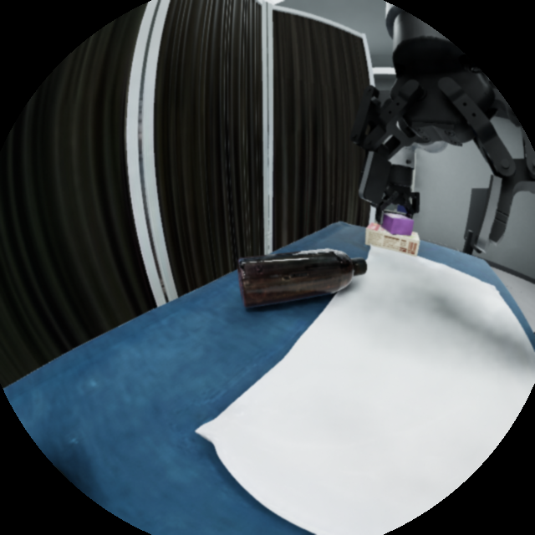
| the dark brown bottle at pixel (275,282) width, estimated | 6.2 cm. |
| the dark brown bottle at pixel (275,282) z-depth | 23.4 cm. |
